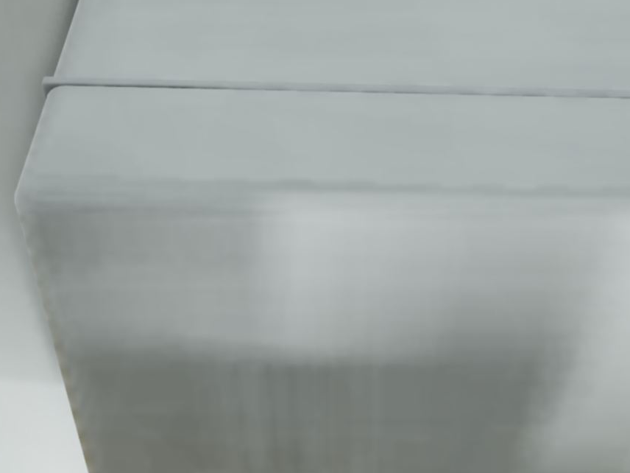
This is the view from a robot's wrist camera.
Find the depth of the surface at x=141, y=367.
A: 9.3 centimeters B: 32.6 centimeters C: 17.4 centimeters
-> A: 9.3 centimeters
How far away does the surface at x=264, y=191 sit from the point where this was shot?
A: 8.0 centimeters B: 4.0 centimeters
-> A: 8.0 centimeters
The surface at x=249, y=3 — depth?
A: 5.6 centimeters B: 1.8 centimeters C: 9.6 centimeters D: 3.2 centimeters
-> C: 9.6 centimeters
